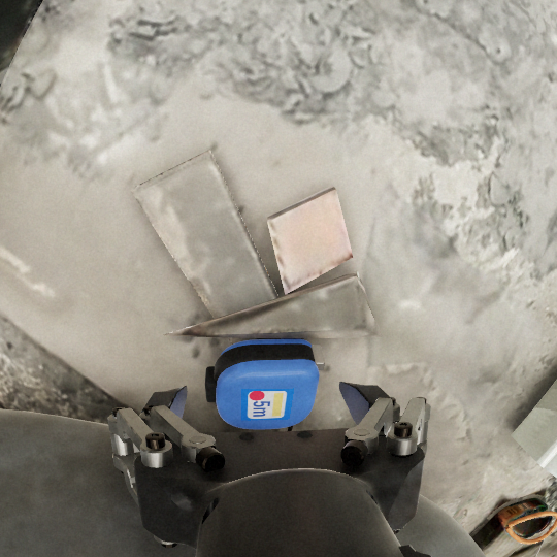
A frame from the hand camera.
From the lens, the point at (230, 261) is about 23 cm away.
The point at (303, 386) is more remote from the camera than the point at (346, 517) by 15 cm.
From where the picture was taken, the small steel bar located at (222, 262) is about 23 cm away.
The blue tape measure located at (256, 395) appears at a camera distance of 23 cm.
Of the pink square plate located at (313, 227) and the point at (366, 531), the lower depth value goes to the point at (366, 531).
